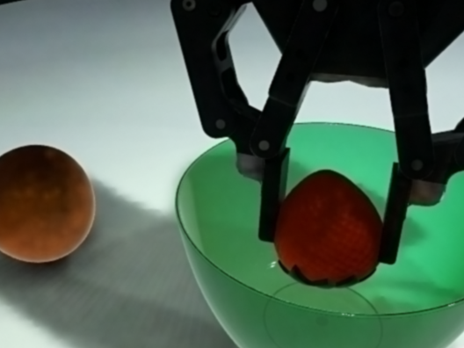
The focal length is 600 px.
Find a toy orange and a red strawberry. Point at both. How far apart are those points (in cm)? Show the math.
Toy orange: pixel (41, 214), depth ≈ 33.5 cm
Red strawberry: pixel (317, 245), depth ≈ 23.7 cm
Offset in the image plane ≈ 13.3 cm
Depth offset = 33.5 - 23.7 = 9.8 cm
Total distance = sqrt(offset in the image plane^2 + depth offset^2) = sqrt(13.3^2 + 9.8^2) = 16.5 cm
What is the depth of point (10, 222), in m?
0.335
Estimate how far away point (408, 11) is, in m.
0.198
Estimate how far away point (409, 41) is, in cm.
20.1
